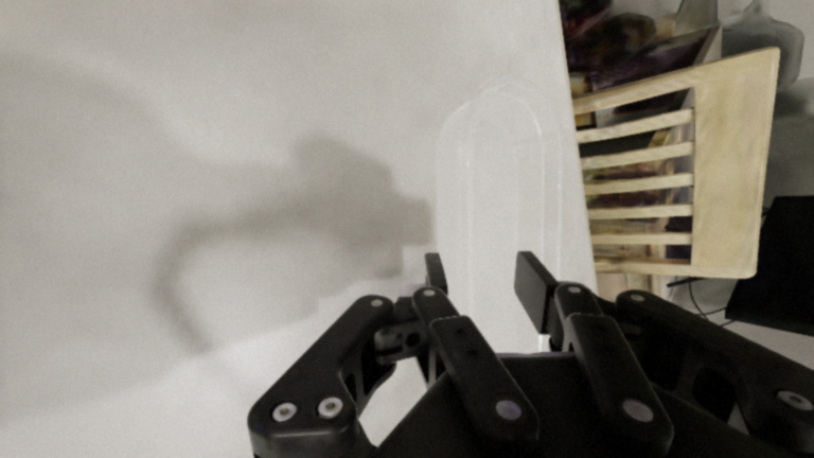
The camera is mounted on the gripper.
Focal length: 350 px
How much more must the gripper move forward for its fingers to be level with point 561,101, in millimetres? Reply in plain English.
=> In the pointing direction, the distance still to close between the jaws and point 561,101 is 179 mm.
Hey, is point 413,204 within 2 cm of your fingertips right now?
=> Nope.
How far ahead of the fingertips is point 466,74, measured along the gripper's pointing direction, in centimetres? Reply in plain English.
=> The along-axis distance from the fingertips to point 466,74 works out to 7.5 cm.
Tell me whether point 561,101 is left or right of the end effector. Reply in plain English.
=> For alignment with point 561,101, the direction of travel is right.
